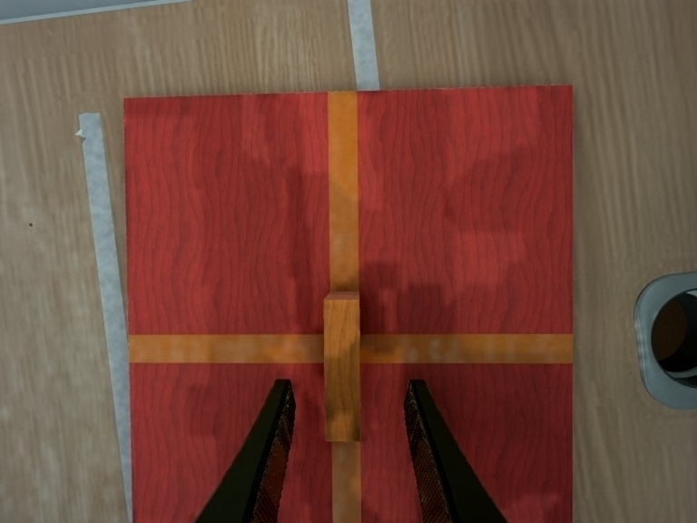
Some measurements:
Measure the surface at [140, 261] to the surface at [232, 190], straight line. (in meters)

0.058

Quick one: depth of the surface at [140, 261] (meters)?

0.135

how far between the surface at [290, 363] and the surface at [592, 268]
(in meters)

0.168

Depth reading at the surface at [290, 363] (meters)?

0.133

